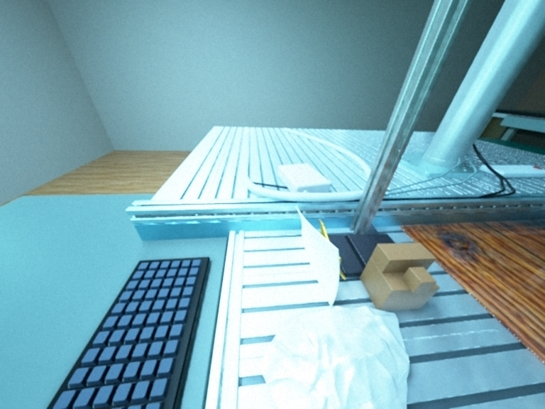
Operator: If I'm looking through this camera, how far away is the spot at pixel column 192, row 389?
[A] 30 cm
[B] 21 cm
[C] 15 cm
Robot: [B] 21 cm
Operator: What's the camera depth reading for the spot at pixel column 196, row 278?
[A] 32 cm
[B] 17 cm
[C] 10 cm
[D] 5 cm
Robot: [A] 32 cm
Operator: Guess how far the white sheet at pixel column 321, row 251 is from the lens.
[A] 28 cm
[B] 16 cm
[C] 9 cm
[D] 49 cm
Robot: [A] 28 cm
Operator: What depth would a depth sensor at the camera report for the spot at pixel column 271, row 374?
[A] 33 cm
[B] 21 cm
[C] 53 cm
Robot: [B] 21 cm
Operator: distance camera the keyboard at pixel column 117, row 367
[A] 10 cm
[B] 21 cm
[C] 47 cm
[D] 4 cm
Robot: [B] 21 cm
